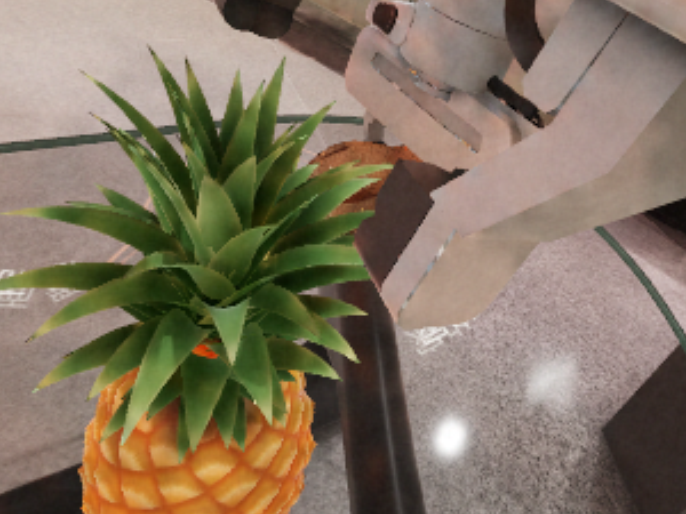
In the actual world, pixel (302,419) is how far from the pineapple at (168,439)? 55 mm.
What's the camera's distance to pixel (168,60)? 1320 mm.
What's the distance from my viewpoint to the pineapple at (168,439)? 196 mm.
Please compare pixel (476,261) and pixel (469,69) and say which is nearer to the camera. Pixel (476,261).
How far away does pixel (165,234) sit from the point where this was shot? 165 mm.
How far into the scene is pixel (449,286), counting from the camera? 68 mm.
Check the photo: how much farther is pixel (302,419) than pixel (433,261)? 169 mm.
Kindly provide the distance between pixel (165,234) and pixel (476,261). 121 mm.
